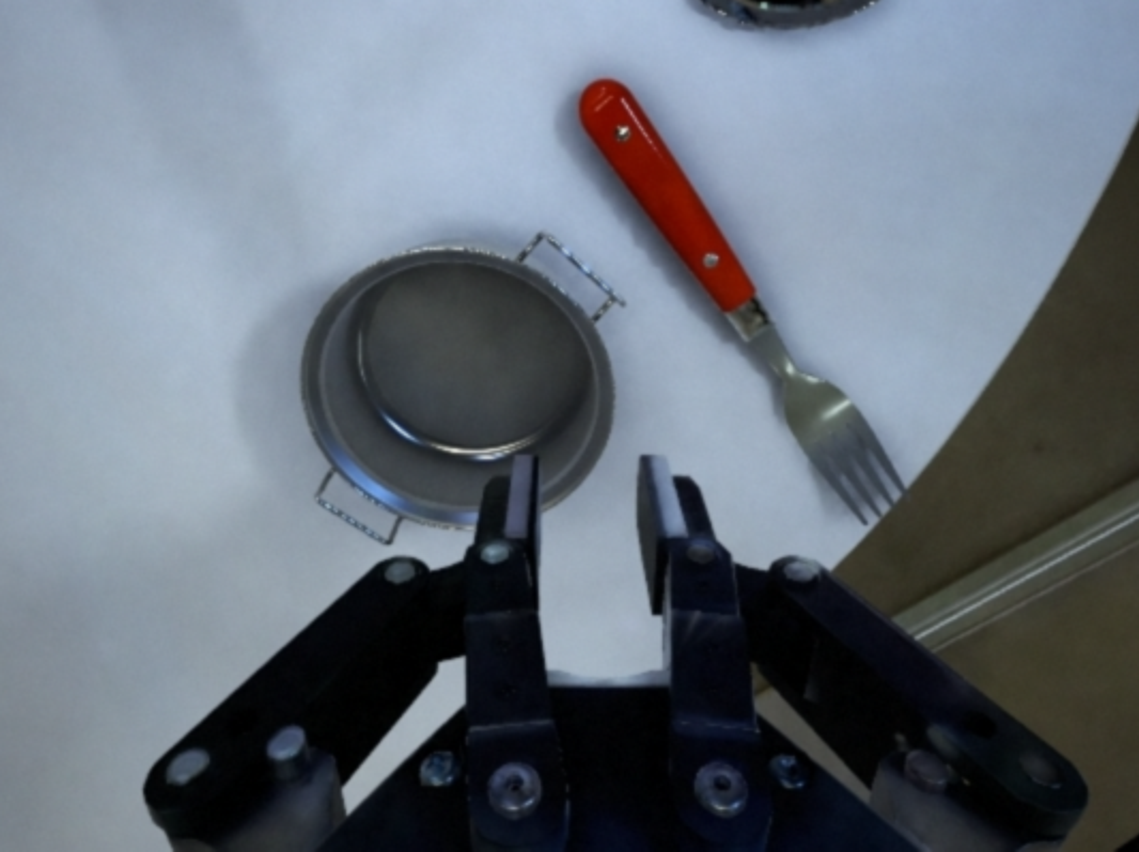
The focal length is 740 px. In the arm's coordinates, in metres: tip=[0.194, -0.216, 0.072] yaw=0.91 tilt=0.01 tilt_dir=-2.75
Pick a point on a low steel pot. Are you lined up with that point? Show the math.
Low steel pot: at (407, 346)
Where the gripper would land: (581, 350)
Offset right in the picture ≈ -0.064 m
Offset up in the picture ≈ 0.001 m
Picture right, in the arm's axes = (cos(yaw), sin(yaw)) = (cos(0.91), sin(0.91)) = (0.614, 0.790)
Picture up, in the arm's axes = (-sin(yaw), cos(yaw)) = (-0.790, 0.614)
Move = offset right · picture right + offset up · picture up = -0.064 · (0.614, 0.790) + 0.001 · (-0.790, 0.614) = (-0.040, -0.050) m
Target = tip + move = (0.194, -0.216) + (-0.040, -0.050) = (0.154, -0.266) m
Length of the move = √((-0.040)² + (-0.050)²) = 0.064 m
Lined up (within 0.02 m)? 0.064 ≥ 0.02, so no
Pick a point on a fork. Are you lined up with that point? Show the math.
Fork: at (610, 129)
Where the gripper would land: (581, 350)
Offset right in the picture ≈ 0.008 m
Offset up in the picture ≈ 0.078 m
Picture right, in the arm's axes = (cos(yaw), sin(yaw)) = (cos(0.91), sin(0.91)) = (0.614, 0.790)
Picture up, in the arm's axes = (-sin(yaw), cos(yaw)) = (-0.790, 0.614)
Move = offset right · picture right + offset up · picture up = 0.008 · (0.614, 0.790) + 0.078 · (-0.790, 0.614) = (-0.057, 0.054) m
Target = tip + move = (0.194, -0.216) + (-0.057, 0.054) = (0.137, -0.162) m
Length of the move = √((-0.057)² + 0.054²) = 0.079 m
Lined up (within 0.02 m)? 0.079 ≥ 0.02, so no
